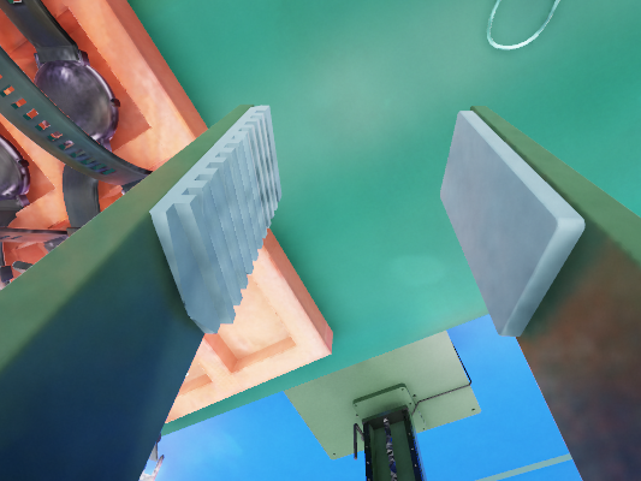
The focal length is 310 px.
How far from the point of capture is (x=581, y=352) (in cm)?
3.4

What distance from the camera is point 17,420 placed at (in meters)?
0.024

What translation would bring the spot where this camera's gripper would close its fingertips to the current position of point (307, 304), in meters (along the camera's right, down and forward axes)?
(-0.019, 0.066, 0.136)

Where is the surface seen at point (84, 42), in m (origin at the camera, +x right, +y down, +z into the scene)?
(-0.126, -0.107, 0.175)

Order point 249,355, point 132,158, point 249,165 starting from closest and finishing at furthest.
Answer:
1. point 249,165
2. point 132,158
3. point 249,355

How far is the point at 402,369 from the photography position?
87.0 cm

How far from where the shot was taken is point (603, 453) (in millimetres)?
30

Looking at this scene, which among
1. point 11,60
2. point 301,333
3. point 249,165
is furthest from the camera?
point 301,333

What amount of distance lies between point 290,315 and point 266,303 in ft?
0.081

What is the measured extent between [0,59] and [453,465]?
5.831 ft

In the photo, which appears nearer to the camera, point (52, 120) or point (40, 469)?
point (40, 469)

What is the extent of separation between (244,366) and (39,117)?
0.592ft

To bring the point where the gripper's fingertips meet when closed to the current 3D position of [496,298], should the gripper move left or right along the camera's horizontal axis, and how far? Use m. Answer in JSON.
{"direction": "right", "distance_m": 0.019}

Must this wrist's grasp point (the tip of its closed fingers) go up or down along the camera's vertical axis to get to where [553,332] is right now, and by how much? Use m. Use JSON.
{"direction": "down", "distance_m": 0.034}

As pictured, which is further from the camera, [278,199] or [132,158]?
[132,158]

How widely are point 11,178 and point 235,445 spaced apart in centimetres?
153.8

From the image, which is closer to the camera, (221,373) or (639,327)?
(639,327)

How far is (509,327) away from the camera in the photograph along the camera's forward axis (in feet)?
0.149

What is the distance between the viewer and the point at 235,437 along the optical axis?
1372 mm

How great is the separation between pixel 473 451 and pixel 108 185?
1.668 m

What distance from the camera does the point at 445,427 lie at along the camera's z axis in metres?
1.266

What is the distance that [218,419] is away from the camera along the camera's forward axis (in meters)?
1.342

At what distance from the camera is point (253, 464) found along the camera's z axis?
1424mm

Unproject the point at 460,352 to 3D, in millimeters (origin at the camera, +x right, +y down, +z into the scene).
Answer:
(533, 428, 1136)

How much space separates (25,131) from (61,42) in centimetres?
5.5

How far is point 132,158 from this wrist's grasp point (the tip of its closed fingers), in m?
0.154

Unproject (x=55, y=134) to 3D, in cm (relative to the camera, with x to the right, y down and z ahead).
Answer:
(-14.5, -5.8, 18.0)
